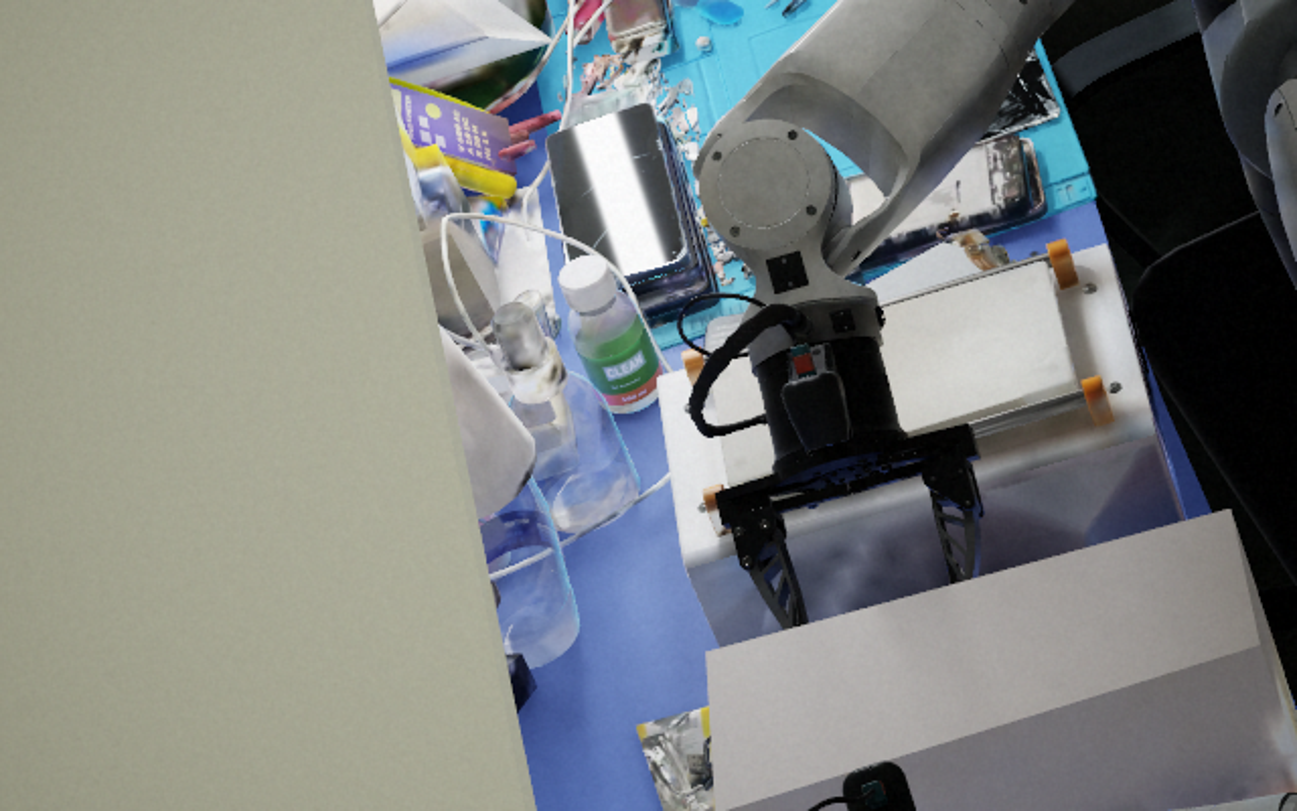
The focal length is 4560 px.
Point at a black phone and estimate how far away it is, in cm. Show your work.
Location: (604, 185)
Edge pixels: (557, 213), (672, 185)
Size in the image = sqrt((672 - 557)^2 + (213 - 185)^2) = 118 px
Actual size: about 7.9 cm
Distance = focal length * actual size / size in the image = 4560 * 7.9 / 118 = 305.3 cm
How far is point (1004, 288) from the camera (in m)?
2.71
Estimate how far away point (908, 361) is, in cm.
268.5
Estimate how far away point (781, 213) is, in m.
2.51
